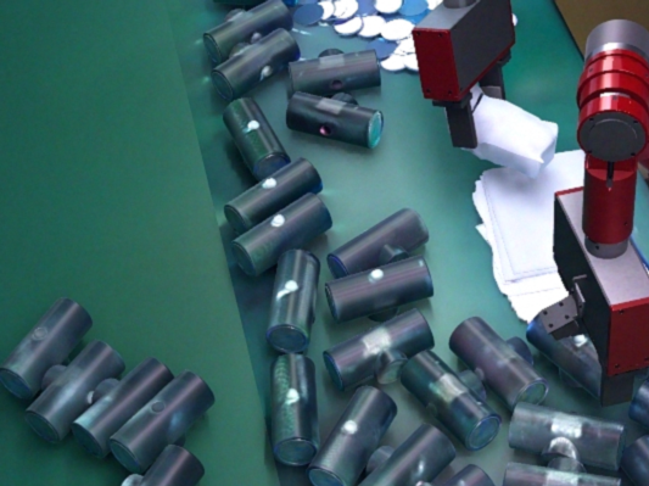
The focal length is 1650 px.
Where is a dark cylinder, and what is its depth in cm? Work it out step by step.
Location: (302, 296)
Edges: (285, 353), (303, 249)
Size in pixels = sqrt((303 - 285)^2 + (353 - 249)^2) = 106 px
Physical size: about 11.8 cm
Depth = focal length * physical size / size in pixels = 1650 * 11.8 / 106 = 183.7 cm
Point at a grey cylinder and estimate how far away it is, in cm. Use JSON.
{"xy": [530, 419], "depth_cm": 162.3}
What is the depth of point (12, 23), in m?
2.21
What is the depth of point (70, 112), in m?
2.08
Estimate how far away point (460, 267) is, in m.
1.84
